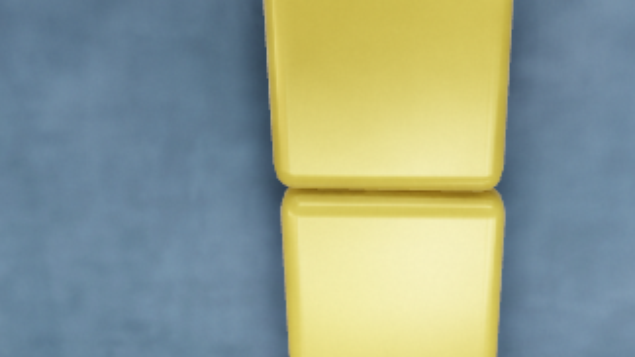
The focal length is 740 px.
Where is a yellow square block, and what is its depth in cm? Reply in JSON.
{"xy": [357, 71], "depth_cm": 20.0}
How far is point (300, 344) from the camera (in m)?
0.233
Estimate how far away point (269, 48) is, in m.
0.200
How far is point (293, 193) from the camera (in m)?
0.218
